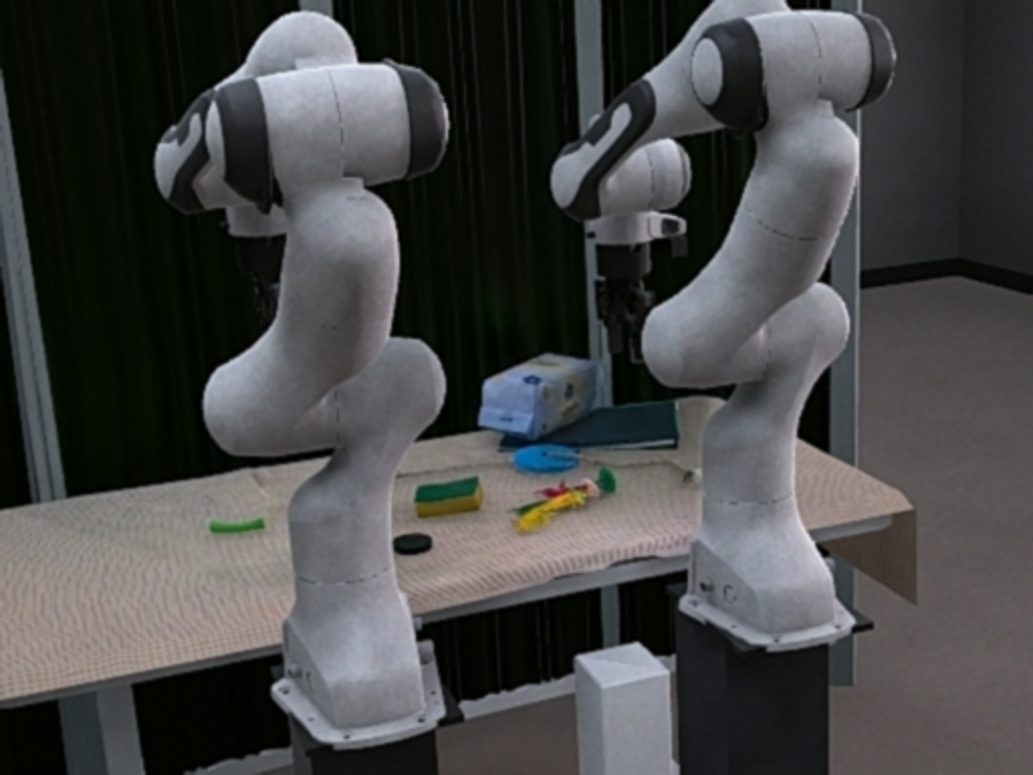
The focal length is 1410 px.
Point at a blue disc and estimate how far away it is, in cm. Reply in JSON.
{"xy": [531, 463], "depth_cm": 223.1}
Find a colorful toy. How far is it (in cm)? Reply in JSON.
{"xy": [525, 521], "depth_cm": 200.6}
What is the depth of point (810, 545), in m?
1.663
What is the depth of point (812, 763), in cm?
175.2
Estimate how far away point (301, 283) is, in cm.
128.4
